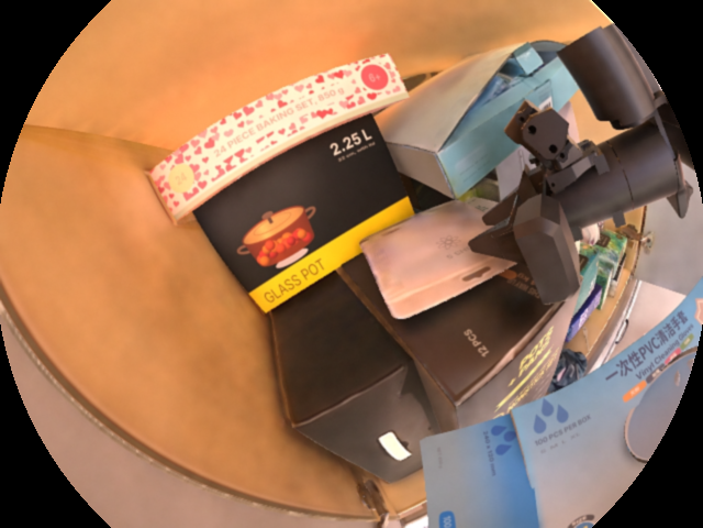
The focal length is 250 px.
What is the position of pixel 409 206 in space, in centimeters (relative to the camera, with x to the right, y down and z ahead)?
(8.8, -8.8, 36.0)

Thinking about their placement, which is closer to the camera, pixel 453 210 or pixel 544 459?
pixel 544 459

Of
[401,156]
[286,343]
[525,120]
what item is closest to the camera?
[525,120]

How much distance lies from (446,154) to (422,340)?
0.174 meters

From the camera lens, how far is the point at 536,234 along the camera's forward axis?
10.4cm

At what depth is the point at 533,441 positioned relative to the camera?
0.261 feet

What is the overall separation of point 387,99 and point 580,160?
194 millimetres

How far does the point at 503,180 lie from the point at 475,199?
0.069m

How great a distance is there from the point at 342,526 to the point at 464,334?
217 mm

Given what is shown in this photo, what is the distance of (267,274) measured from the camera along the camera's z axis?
1.060 ft

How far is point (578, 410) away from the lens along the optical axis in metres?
0.076

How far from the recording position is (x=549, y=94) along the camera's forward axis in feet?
0.624

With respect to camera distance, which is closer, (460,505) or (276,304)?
(460,505)

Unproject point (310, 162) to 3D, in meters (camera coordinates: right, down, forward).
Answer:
(-0.052, -0.129, 0.291)

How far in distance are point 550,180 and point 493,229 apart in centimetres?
6.4

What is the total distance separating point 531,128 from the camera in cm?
12.1

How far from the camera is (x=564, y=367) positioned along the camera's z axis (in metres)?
0.293

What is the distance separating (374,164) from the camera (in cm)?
31.9

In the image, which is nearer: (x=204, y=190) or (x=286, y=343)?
(x=204, y=190)

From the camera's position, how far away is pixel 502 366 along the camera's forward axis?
134 mm

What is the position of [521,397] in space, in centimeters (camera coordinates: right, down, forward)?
(18.2, 14.3, 19.2)

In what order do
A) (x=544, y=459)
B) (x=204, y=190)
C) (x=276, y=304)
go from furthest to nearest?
(x=276, y=304) > (x=204, y=190) > (x=544, y=459)

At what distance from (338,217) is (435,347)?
21.7 centimetres
